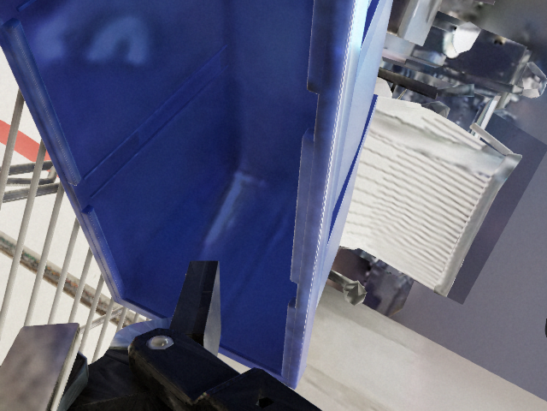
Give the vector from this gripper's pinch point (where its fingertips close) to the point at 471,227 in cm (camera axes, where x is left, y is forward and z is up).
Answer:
(-43.4, 124.1, -3.2)

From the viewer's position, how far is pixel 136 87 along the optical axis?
1.023 feet

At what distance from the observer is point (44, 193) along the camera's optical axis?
30.6 cm

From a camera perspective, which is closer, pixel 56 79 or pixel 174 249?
pixel 56 79

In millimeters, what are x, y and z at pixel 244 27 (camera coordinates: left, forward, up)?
(17, 352, 103)

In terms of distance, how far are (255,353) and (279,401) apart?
0.966 feet

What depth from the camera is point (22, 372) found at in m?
0.10

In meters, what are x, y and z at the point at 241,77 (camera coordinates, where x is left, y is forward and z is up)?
(0.020, 0.385, 0.082)

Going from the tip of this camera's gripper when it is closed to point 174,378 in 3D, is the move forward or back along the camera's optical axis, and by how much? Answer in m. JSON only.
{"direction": "back", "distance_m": 0.070}

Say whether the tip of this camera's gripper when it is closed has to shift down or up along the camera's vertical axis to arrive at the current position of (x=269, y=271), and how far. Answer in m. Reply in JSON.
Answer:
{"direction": "down", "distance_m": 0.025}

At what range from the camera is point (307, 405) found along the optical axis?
0.288ft

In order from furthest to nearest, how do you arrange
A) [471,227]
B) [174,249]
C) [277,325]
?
[471,227] > [174,249] > [277,325]

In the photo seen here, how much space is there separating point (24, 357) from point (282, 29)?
10.79 inches

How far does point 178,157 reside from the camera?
1.264 ft

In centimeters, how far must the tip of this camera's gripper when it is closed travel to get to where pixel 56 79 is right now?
16.8

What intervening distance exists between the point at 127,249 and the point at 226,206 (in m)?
0.08

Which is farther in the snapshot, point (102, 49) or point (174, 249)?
point (174, 249)

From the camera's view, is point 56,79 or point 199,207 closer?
point 56,79

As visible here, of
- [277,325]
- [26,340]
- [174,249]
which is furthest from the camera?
[174,249]

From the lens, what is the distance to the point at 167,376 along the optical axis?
10.1cm

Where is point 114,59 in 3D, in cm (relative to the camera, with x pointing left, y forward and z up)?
(7.5, 28.7, 6.9)

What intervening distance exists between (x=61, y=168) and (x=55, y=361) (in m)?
0.21

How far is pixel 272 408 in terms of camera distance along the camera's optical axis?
87 millimetres

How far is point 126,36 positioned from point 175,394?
0.739 ft

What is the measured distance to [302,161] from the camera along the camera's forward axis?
7.95 inches

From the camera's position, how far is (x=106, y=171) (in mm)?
322

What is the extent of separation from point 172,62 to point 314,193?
0.16 meters
